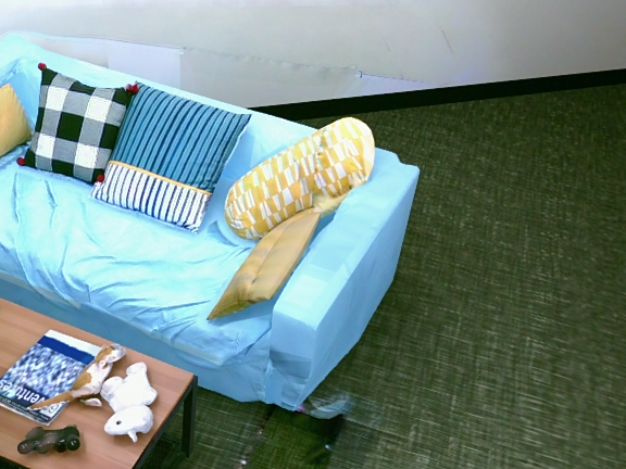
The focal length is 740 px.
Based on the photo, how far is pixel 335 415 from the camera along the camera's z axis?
2721 millimetres

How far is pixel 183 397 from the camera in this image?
86.25 inches

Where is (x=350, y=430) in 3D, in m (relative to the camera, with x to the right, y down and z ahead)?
(0.136, 0.709, 2.679)

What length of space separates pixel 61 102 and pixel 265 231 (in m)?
0.955

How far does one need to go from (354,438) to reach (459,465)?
0.382 metres

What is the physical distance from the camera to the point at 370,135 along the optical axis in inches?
106.21

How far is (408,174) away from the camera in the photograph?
8.956ft

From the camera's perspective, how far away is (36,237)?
2.643 m

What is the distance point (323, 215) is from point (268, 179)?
253 mm

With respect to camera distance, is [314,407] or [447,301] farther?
[447,301]

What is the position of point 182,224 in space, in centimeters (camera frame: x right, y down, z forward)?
(-47.1, -3.7, 270.1)

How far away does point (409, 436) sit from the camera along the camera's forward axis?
2.680m

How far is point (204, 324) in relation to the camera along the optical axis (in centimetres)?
242.1

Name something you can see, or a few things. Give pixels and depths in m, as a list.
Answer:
- white plush unicorn (127, 405): 2.071 m
- blue magazine (51, 367): 2.195 m
- mustard pillow (245, 292): 2.287 m

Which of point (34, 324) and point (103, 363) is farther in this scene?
point (34, 324)

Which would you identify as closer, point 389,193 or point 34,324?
point 34,324

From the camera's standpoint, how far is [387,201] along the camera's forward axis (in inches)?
102.46

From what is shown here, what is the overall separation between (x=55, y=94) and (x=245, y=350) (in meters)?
1.301
